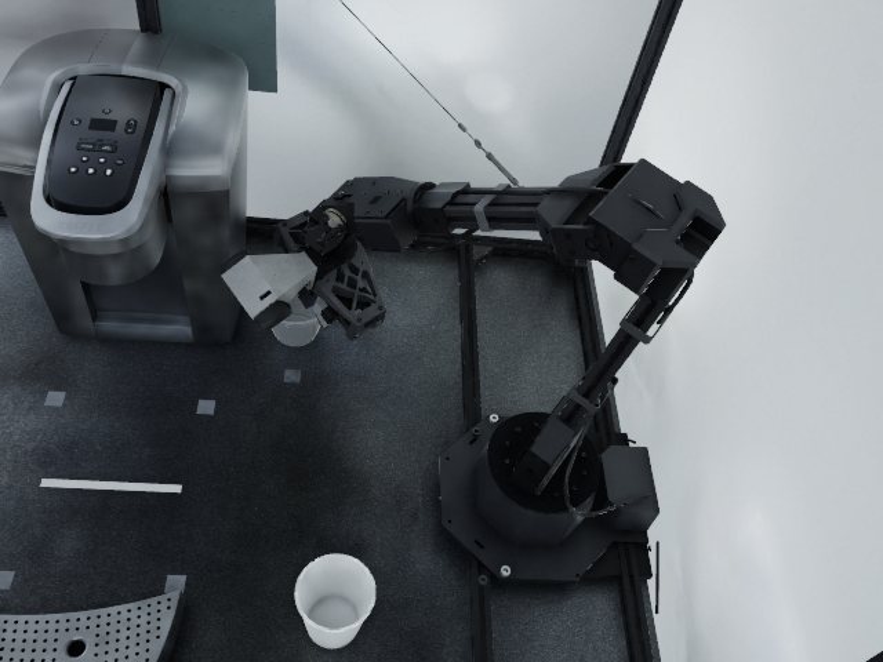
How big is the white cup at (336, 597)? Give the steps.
Actual size ≈ 8.9 cm
Edges: (317, 558), (355, 635)
Size in the image = √((355 − 317)² + (635 − 558)²) = 86 px
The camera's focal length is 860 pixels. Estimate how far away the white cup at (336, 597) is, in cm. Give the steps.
Distance = focal length × actual size / size in the image = 860 × 8.9 / 86 = 89.0 cm
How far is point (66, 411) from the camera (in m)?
0.990
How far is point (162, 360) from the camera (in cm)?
105.1
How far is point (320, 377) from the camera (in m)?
1.066
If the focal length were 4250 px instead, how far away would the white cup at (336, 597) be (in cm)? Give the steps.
Distance = focal length × actual size / size in the image = 4250 × 8.9 / 86 = 439.8 cm
